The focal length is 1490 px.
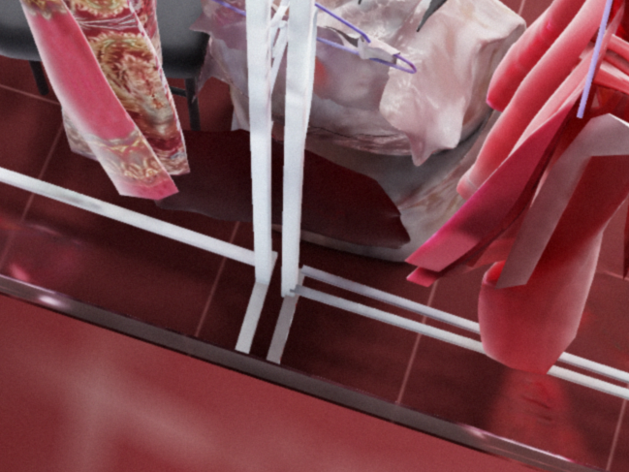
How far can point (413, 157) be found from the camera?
92.75 inches

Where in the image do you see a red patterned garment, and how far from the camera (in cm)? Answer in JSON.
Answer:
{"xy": [91, 1], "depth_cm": 170.4}

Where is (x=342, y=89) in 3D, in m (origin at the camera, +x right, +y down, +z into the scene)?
(0.042, -0.219, 2.222)

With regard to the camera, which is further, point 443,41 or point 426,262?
point 443,41

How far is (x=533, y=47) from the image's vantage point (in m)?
1.872

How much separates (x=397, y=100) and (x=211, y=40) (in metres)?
0.321

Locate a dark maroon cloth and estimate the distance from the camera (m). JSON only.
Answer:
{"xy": [359, 210], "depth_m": 2.450}

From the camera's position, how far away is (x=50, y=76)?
1709mm

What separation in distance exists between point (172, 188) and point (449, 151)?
0.866 metres

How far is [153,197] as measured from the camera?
6.418 feet

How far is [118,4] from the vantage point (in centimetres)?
171.2

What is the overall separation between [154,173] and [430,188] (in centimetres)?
82.3

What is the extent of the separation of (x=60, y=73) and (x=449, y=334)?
120.8 centimetres

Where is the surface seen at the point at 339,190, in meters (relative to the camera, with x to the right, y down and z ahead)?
(0.041, -0.073, 2.398)

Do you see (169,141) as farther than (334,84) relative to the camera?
No

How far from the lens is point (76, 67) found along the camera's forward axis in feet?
5.521

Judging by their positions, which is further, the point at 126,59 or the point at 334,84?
the point at 334,84

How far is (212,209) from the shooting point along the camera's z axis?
2.627 metres

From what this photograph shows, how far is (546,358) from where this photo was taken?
2328mm
